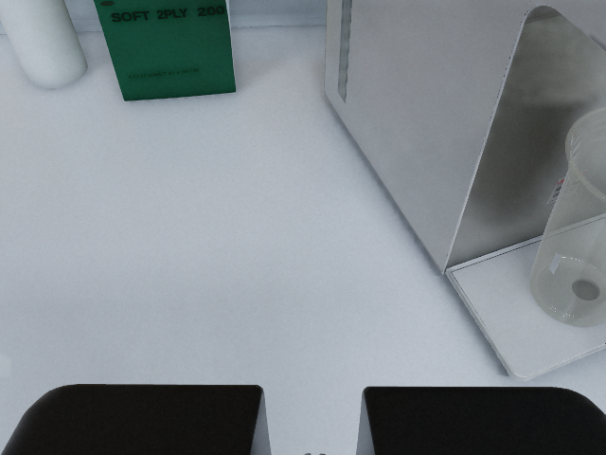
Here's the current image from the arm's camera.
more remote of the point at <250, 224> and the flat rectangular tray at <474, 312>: the point at <250, 224>
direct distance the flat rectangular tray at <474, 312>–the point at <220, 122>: 310 millimetres
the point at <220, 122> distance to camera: 596 millimetres
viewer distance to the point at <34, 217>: 522 millimetres
